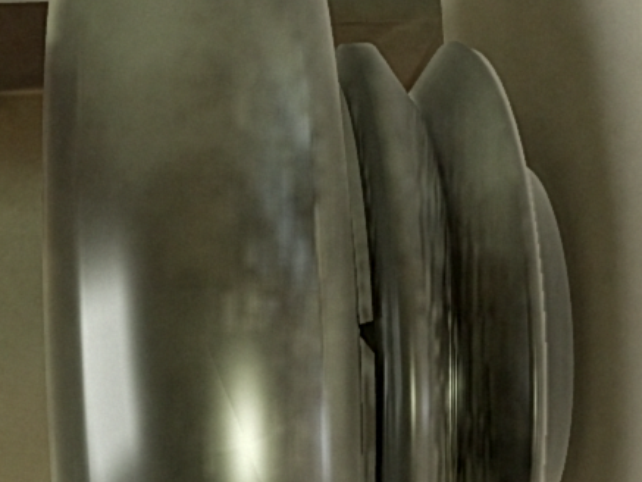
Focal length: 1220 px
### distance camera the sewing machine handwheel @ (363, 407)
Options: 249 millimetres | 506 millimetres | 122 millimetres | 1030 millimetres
122 millimetres

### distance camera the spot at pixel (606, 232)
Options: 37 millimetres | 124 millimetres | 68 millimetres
124 millimetres

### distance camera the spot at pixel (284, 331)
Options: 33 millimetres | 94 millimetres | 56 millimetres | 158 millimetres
94 millimetres

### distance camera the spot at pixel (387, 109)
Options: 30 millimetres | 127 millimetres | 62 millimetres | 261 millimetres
127 millimetres

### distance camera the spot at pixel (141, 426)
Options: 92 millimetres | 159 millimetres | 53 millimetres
92 millimetres

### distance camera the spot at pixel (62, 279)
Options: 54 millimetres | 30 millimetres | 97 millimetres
97 millimetres

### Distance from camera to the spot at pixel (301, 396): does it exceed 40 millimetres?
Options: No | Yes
Yes

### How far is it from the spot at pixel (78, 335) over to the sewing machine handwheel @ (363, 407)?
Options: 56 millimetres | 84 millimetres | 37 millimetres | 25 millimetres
37 millimetres

